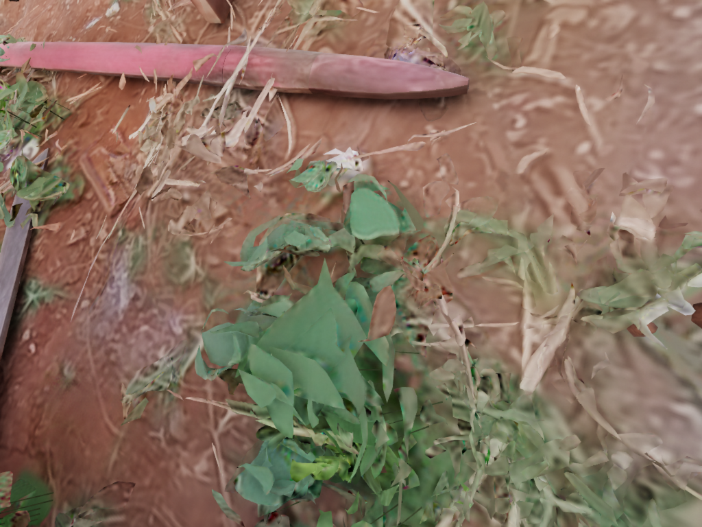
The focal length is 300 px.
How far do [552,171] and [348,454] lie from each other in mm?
210

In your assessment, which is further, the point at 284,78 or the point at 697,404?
the point at 284,78

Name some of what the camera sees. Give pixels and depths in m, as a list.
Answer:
- weed (223, 343): 0.187 m

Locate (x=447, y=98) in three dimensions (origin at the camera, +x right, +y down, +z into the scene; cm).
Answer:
(7.2, -12.3, 22.3)

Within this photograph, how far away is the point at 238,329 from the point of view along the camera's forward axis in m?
0.17

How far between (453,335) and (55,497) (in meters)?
0.34

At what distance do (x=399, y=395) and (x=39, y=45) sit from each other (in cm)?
63.4

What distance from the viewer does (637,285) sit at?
0.492 feet

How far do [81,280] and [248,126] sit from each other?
0.22m

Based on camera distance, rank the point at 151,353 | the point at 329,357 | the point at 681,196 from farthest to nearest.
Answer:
the point at 151,353 > the point at 681,196 > the point at 329,357

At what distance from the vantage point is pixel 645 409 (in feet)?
0.54

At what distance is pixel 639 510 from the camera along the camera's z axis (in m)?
0.15

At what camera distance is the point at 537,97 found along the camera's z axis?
0.20 metres

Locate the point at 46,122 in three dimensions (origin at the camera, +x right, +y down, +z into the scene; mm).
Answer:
(-392, -182, 385)

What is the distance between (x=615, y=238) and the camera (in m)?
0.17

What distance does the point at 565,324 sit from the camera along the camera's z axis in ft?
0.58

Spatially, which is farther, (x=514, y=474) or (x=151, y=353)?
(x=151, y=353)

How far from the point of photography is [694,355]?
16.3 centimetres
